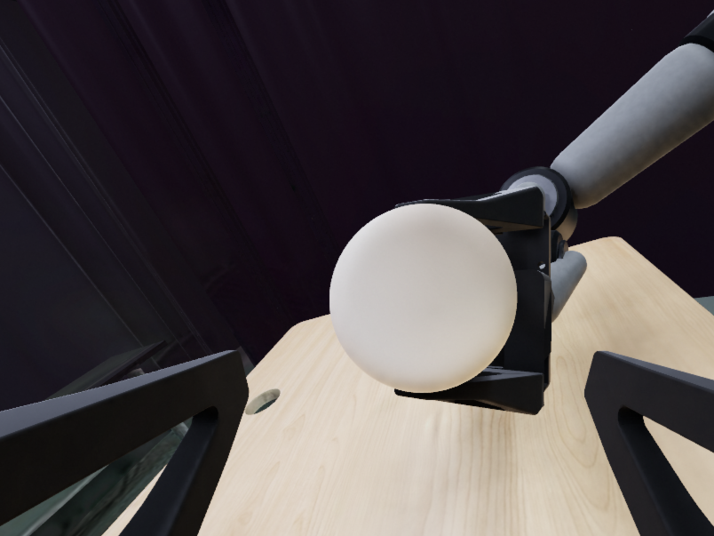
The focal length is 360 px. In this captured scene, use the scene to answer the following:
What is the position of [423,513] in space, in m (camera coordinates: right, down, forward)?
(0.050, 0.175, 0.226)

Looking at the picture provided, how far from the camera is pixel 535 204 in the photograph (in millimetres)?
162

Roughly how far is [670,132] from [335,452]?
0.384 m

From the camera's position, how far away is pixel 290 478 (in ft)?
1.057

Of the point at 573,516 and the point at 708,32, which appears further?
the point at 708,32

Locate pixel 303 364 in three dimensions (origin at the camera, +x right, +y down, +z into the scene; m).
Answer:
(-0.069, 0.155, 0.548)

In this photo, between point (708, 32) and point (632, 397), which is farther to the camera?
point (708, 32)

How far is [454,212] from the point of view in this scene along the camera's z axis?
0.117 m

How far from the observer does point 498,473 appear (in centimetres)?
22.6

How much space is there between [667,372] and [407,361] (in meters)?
0.069

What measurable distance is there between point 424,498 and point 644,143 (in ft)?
1.018

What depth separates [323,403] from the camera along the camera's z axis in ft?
1.373

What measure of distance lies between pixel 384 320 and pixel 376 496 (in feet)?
0.711

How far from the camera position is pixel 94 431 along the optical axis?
54mm

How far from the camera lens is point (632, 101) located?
255 millimetres

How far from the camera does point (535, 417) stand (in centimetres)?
25.6

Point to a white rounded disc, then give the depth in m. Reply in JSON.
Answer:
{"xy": [434, 279], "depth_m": 0.113}
